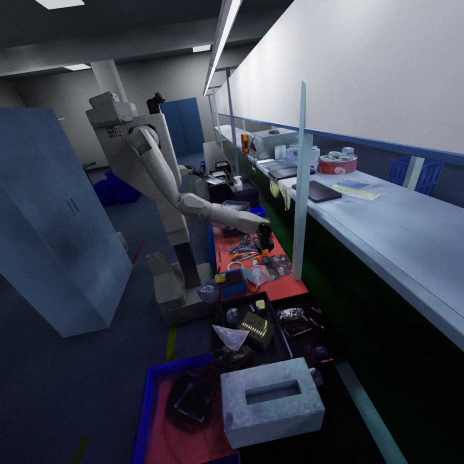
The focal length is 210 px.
Comparing the blue box near (238,287) with the dark crumpled bag near (244,354), the nearer to the camera is the dark crumpled bag.
The z-distance from the camera to the light grey block near (290,390) is 62.2 cm.
From the light grey block near (290,390) to the dark crumpled bag near (244,354) it is 16.8 cm.
